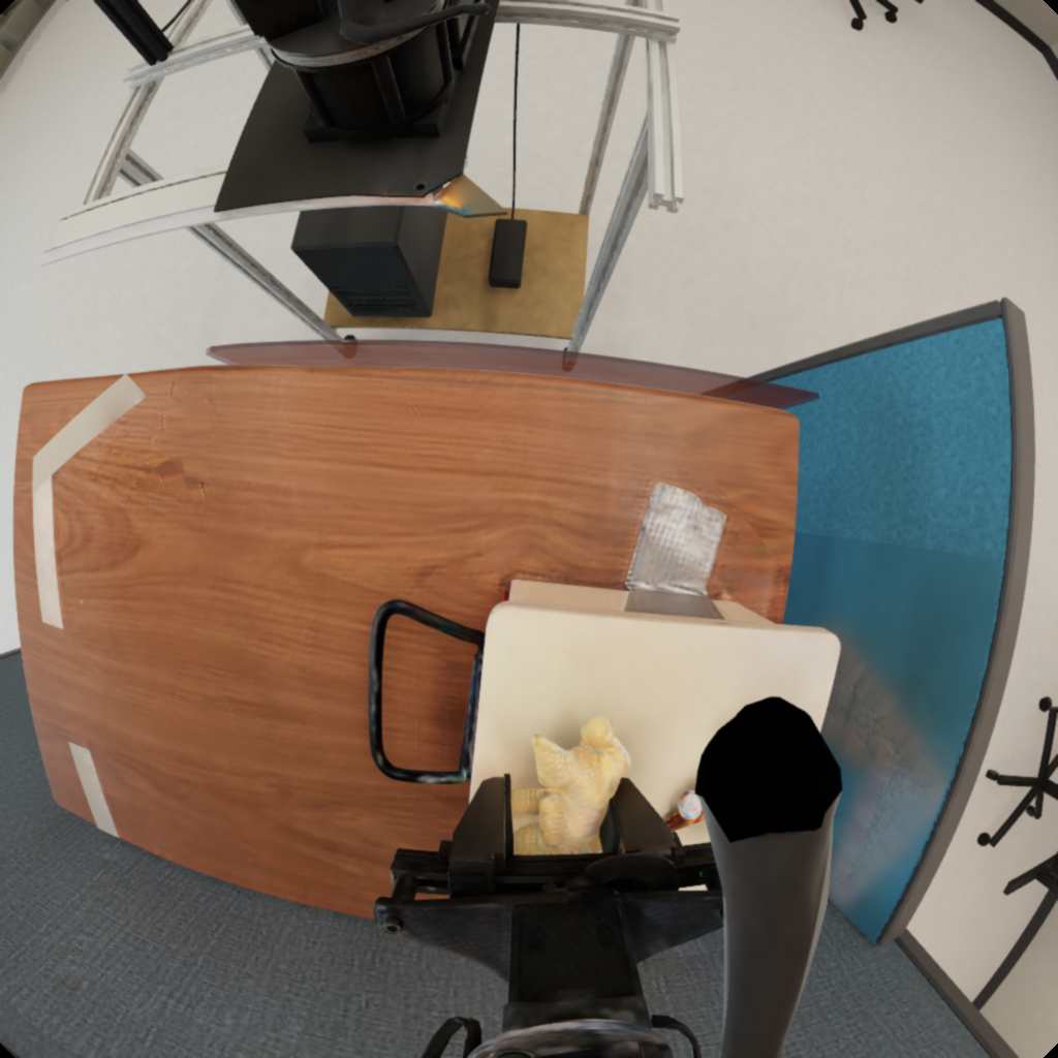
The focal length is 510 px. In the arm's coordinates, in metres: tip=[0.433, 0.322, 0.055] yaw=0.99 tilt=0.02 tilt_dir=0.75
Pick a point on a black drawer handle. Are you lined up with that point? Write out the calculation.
Black drawer handle: at (377, 670)
Going straight down, the gripper lands at: (552, 779)
Error right in the picture ≈ -0.084 m
Error up in the picture ≈ 0.025 m
Picture right, in the arm's axes = (cos(yaw), sin(yaw)) = (cos(0.99), sin(0.99)) = (0.549, 0.836)
Picture up, in the arm's axes = (-sin(yaw), cos(yaw)) = (-0.836, 0.549)
Move = error right × picture right + error up × picture up = -0.084 × (0.549, 0.836) + 0.025 × (-0.836, 0.549) = (-0.067, -0.056) m
Target = tip + move = (0.433, 0.322) + (-0.067, -0.056) = (0.366, 0.266) m
Length of the move = √((-0.067)² + (-0.056)²) = 0.087 m
Lined up (within 0.02 m)? 0.087 ≥ 0.02, so no
